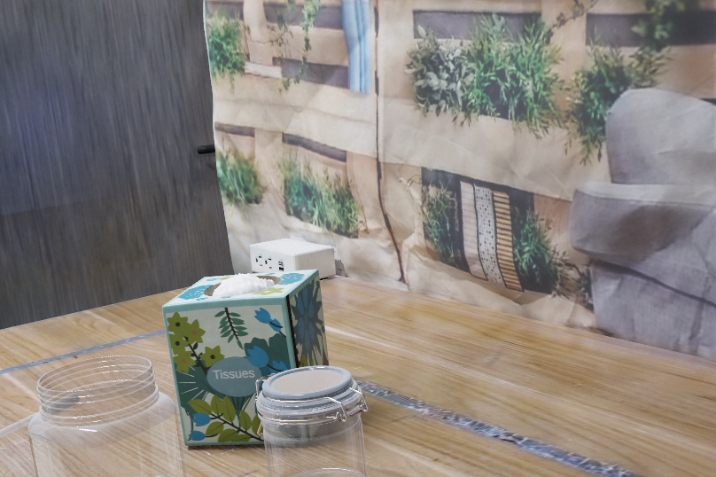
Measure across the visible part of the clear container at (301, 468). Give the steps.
Real size ≈ 7.5 cm
Opposite edges: (264, 441), (363, 433)
Size in pixels = √((363 − 264)² + (441 − 433)²) = 99 px
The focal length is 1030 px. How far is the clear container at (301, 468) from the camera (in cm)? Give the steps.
Distance = focal length × real size ÷ size in pixels = 1030 × 7.5 ÷ 99 = 78.0 cm
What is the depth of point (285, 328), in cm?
86.6
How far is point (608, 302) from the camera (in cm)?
110.6
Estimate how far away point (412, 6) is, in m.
1.238
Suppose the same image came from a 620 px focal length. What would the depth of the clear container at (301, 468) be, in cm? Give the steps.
Distance = focal length × real size ÷ size in pixels = 620 × 7.5 ÷ 99 = 47.0 cm
